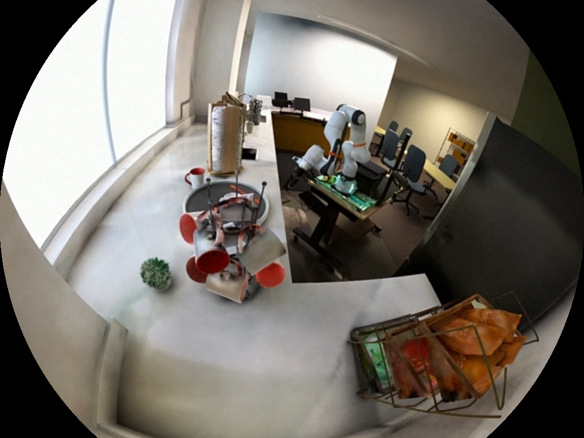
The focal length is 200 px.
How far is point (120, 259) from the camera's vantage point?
63.3 centimetres

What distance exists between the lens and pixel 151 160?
1.289m

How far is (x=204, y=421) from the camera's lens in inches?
12.37

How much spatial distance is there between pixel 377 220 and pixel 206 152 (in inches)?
94.66

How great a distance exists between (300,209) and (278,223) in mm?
1629

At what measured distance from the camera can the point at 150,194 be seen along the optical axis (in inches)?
38.78

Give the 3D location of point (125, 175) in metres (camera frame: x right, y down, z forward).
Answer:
(-1.062, -0.278, 0.956)

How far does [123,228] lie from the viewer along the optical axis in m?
0.753

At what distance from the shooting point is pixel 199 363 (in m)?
0.453

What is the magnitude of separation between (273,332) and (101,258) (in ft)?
2.642

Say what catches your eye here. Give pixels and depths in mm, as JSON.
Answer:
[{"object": "mug rack", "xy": [232, 233], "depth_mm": 480}, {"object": "wooden cup organizer", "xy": [228, 143], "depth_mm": 1136}, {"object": "hanging mug", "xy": [222, 257], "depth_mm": 517}, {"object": "wire basket", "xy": [376, 386], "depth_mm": 403}]

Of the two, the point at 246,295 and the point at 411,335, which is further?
the point at 246,295

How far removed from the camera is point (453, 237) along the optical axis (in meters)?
0.848

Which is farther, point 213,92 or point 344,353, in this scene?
point 213,92

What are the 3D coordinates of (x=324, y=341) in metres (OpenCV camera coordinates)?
(0.109, 0.414, 0.587)

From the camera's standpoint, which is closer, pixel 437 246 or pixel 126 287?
pixel 126 287

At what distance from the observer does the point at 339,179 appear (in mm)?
1565

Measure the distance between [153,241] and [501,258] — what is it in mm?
1573
